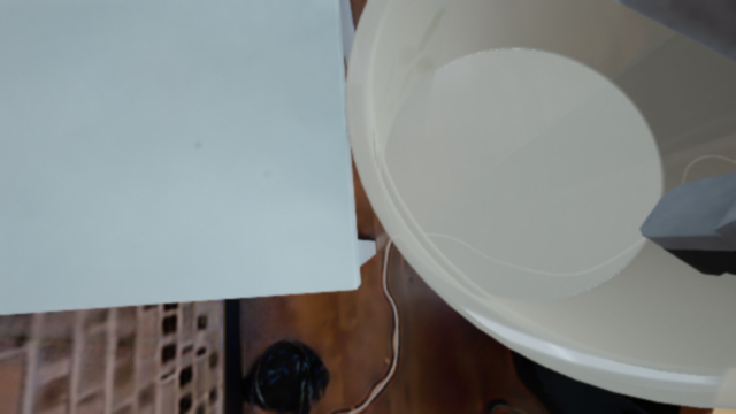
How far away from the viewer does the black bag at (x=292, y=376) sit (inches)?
34.0
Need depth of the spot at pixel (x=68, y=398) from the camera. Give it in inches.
18.9
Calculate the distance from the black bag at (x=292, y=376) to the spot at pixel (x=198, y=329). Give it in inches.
13.8
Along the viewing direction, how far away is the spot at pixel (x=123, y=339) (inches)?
23.1
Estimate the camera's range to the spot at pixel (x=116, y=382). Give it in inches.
22.2
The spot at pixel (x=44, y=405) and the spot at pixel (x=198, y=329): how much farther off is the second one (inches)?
14.1
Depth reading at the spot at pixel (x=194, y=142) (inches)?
10.6
